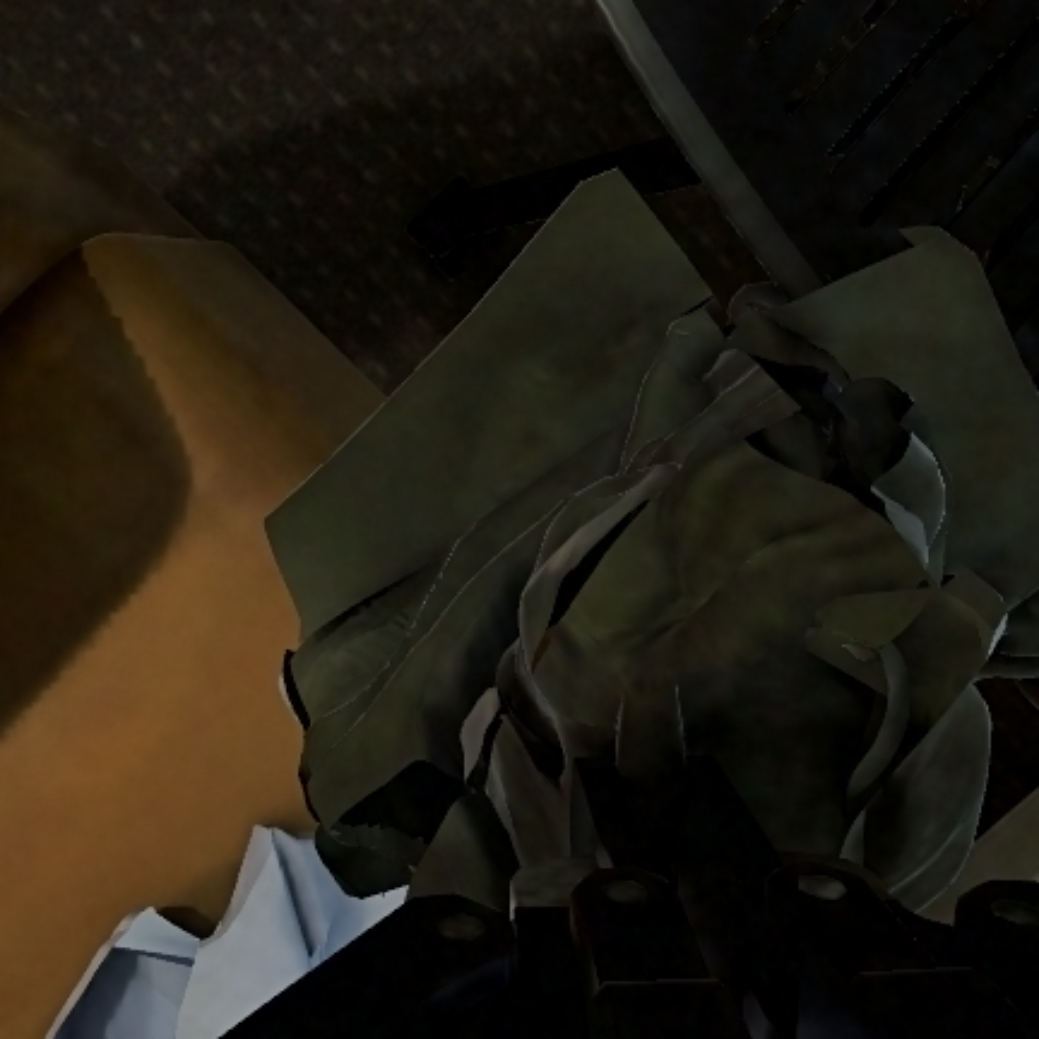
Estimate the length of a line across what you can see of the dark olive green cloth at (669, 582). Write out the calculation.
Physical size ~ 15.2 cm
Endpoints: (428, 356), (964, 860)
Size in the image = sqrt((964 - 428)**2 + (860 - 356)**2) = 736 px
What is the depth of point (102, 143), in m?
0.85
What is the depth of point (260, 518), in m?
0.47
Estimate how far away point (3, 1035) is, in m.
0.52
